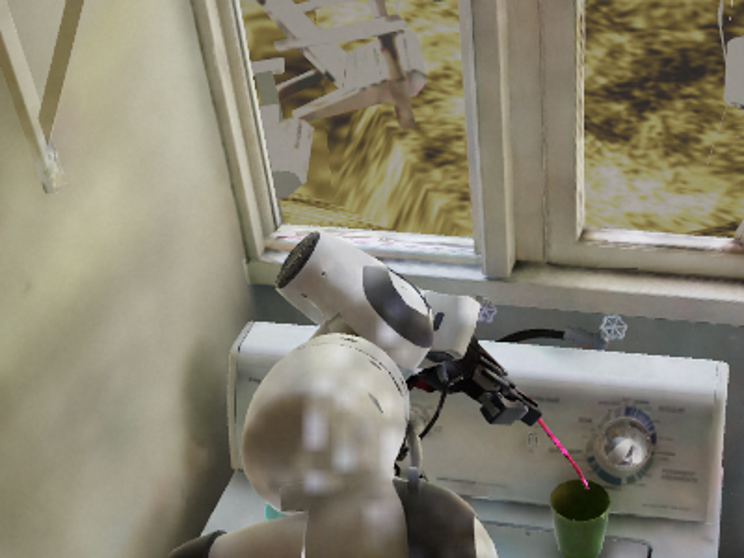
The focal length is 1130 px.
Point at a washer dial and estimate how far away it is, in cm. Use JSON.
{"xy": [616, 441], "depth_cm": 144.0}
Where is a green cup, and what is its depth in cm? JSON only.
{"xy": [584, 538], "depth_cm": 140.1}
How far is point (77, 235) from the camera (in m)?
1.287
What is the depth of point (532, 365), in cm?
147.8
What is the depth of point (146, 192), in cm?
143.1
